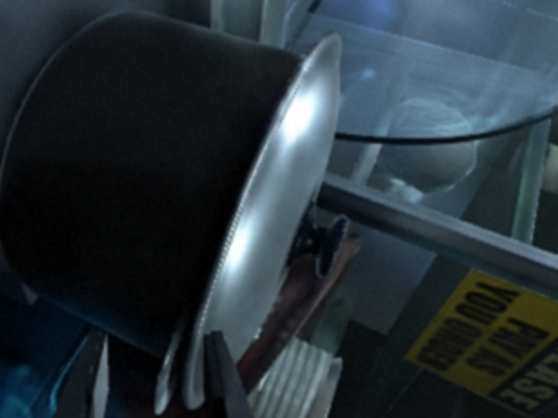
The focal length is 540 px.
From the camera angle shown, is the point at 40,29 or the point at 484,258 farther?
the point at 484,258

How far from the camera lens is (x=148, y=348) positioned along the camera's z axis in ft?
1.396

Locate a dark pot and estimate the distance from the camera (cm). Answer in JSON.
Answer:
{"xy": [140, 160], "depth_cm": 35.7}

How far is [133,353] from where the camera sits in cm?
60.1

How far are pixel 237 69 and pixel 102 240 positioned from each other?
0.158 metres

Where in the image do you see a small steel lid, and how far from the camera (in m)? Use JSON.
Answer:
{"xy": [268, 215], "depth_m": 0.358}

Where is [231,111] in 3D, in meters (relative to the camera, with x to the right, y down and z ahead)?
(-0.033, -0.066, 0.367)

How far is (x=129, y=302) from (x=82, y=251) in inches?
2.00

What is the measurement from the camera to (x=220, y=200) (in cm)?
35.0

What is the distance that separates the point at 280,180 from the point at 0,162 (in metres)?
0.227

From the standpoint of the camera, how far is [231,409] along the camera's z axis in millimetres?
160

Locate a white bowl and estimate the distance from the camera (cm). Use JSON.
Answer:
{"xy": [328, 397], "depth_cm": 82.0}

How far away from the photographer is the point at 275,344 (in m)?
0.610

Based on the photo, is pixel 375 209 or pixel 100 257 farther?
pixel 375 209

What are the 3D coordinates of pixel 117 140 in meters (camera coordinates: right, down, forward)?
(-0.112, -0.047, 0.361)

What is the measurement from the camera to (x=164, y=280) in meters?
0.365

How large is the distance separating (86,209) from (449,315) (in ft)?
1.904

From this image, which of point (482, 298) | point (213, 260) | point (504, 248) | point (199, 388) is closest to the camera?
point (213, 260)

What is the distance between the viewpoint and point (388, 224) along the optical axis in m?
0.716

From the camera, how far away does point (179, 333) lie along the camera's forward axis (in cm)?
35.1
